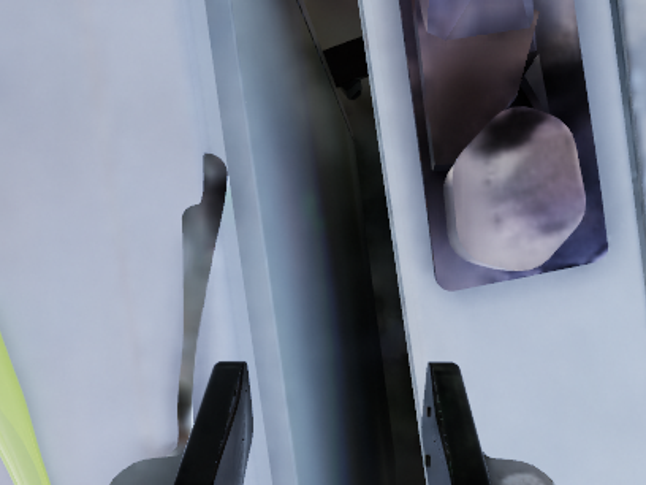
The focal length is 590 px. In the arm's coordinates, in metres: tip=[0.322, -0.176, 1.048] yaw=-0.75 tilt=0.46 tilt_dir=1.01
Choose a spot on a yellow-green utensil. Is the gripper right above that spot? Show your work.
Yellow-green utensil: at (13, 416)
Going straight down, the gripper lands at: (395, 267)
Gap right in the image ≈ -0.136 m
Gap up in the image ≈ -0.031 m
Image right, in the arm's axes = (cos(yaw), sin(yaw)) = (cos(-0.75), sin(-0.75)) = (0.732, -0.682)
Image up, in the arm's axes = (-sin(yaw), cos(yaw)) = (0.682, 0.732)
Move = gap right * image right + gap up * image up = -0.136 * (0.732, -0.682) + (-0.031) * (0.682, 0.732) = (-0.121, 0.070) m
New position = tip + move = (0.322, -0.176) + (-0.121, 0.070) = (0.201, -0.106) m
Length of the move = sqrt((-0.121)^2 + 0.070^2) = 0.140 m
Lined up (within 0.02 m)? 0.140 >= 0.02, so no
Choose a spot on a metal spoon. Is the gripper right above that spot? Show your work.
Metal spoon: at (197, 276)
Going straight down, the gripper lands at: (395, 267)
Gap right in the image ≈ -0.061 m
Gap up in the image ≈ 0.023 m
Image right, in the arm's axes = (cos(yaw), sin(yaw)) = (cos(-0.75), sin(-0.75)) = (0.732, -0.682)
Image up, in the arm's axes = (-sin(yaw), cos(yaw)) = (0.682, 0.732)
Move = gap right * image right + gap up * image up = -0.061 * (0.732, -0.682) + 0.023 * (0.682, 0.732) = (-0.029, 0.058) m
New position = tip + move = (0.322, -0.176) + (-0.029, 0.058) = (0.293, -0.118) m
Length of the move = sqrt((-0.029)^2 + 0.058^2) = 0.065 m
Lined up (within 0.02 m)? 0.065 >= 0.02, so no
